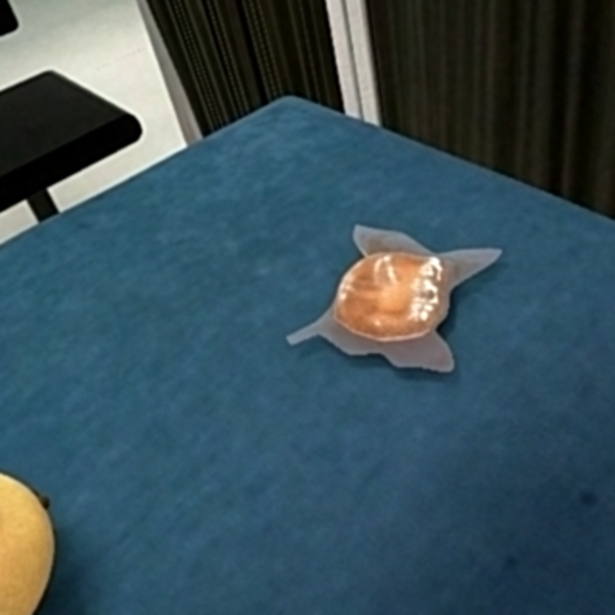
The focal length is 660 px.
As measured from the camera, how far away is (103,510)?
1.284 ft

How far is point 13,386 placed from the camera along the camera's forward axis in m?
0.476

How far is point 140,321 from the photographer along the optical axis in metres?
0.498

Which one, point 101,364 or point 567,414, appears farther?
point 101,364

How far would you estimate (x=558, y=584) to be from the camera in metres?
0.313

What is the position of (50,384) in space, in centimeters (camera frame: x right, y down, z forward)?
(-17.5, 5.1, 47.0)

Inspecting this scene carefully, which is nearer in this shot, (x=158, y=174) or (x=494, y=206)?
(x=494, y=206)

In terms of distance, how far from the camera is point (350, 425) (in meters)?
0.397

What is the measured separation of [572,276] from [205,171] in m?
0.356

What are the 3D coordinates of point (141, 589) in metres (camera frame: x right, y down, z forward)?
(-0.083, 0.141, 0.354)

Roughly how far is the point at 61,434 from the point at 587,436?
1.044 feet

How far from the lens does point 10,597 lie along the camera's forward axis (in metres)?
0.308

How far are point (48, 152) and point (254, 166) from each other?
756 millimetres

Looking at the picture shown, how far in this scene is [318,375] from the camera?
429 millimetres

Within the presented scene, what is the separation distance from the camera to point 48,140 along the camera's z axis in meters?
1.264

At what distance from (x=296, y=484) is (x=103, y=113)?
3.677ft

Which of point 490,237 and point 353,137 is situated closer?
point 490,237
